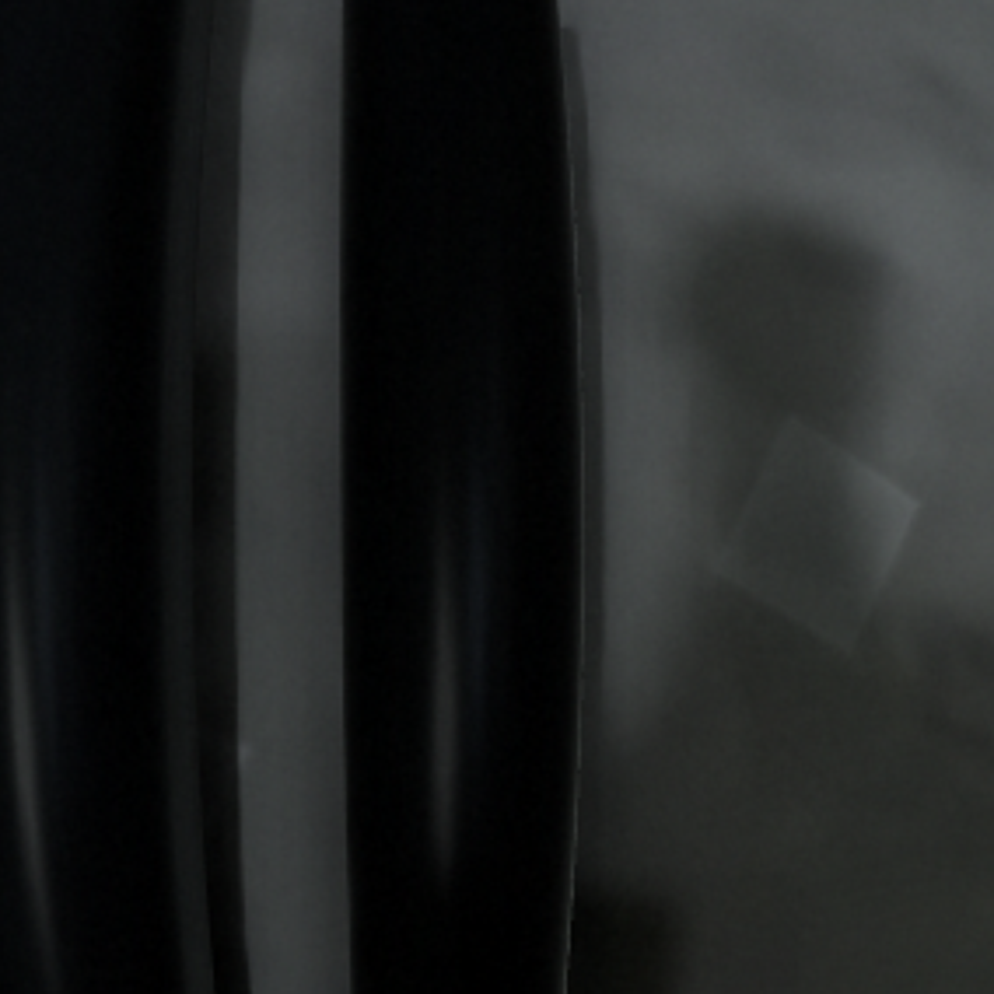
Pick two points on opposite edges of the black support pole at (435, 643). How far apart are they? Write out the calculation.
Physical size ≈ 2.6 cm
Endpoints: (343, 643), (584, 643)
Size in the image = 584 − 343 = 241 px
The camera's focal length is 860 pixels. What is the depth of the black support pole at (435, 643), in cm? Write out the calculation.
Distance = focal length × physical size ÷ size in the image = 860 × 2.6 ÷ 241 = 9.3 cm
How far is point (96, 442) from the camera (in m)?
0.088
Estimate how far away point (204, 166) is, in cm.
10.8
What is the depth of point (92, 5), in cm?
8.1
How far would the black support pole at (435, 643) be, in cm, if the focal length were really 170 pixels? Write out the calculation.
Distance = focal length × physical size ÷ size in the image = 170 × 2.6 ÷ 241 = 1.8 cm
